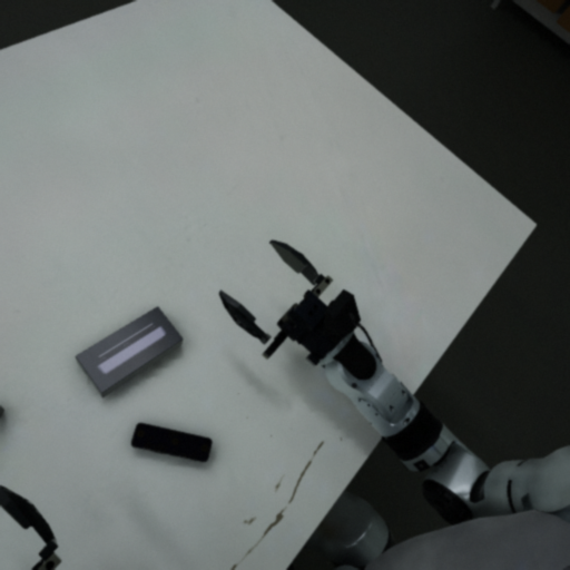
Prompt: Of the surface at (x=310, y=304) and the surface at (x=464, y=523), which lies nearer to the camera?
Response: The surface at (x=464, y=523).

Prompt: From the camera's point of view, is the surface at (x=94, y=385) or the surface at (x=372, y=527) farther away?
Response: The surface at (x=372, y=527).

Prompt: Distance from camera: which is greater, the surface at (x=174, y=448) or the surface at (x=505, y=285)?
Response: The surface at (x=505, y=285).

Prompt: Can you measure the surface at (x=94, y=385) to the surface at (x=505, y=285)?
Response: 1.702 m.

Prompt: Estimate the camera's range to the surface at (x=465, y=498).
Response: 0.535 m.

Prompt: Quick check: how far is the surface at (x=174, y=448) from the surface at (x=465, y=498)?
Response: 0.328 m.

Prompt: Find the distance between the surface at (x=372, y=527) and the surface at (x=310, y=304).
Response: 0.370 m.

